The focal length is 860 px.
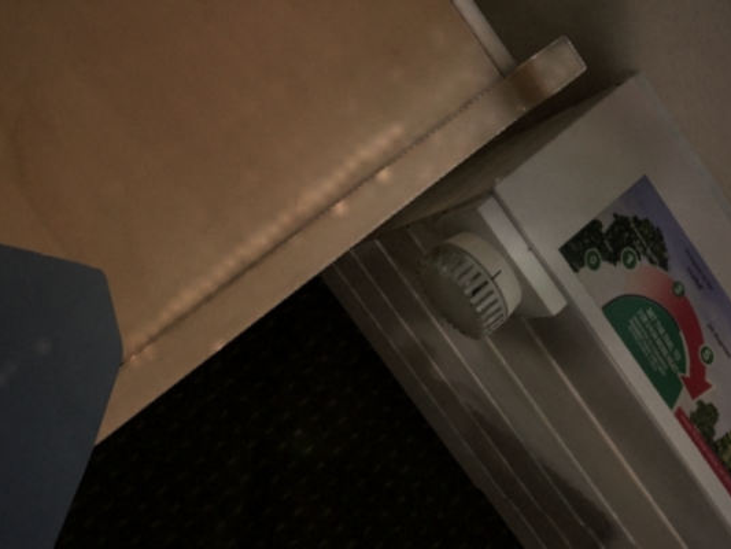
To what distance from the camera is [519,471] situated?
765 millimetres

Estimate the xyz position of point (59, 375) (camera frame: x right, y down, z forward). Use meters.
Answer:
(-0.026, 0.009, 0.074)

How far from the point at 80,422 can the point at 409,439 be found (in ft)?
3.357

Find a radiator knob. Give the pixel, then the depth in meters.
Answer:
(471, 284), 0.481 meters

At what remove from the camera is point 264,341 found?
1037mm

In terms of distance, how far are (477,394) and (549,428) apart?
0.307 ft

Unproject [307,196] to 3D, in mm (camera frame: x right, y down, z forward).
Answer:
(-24, -32, 357)

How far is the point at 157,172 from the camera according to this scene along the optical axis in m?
0.341

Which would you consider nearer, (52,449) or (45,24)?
(52,449)

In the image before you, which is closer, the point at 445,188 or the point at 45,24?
the point at 45,24

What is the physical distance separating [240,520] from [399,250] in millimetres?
503

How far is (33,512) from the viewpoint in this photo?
7.0cm

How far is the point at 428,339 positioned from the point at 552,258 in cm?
26.5

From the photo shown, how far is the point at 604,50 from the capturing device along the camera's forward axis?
0.527 m

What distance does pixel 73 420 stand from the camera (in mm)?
77

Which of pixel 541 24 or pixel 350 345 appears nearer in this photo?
pixel 541 24

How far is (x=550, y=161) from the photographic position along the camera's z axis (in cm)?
48.9

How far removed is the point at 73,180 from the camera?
331 millimetres
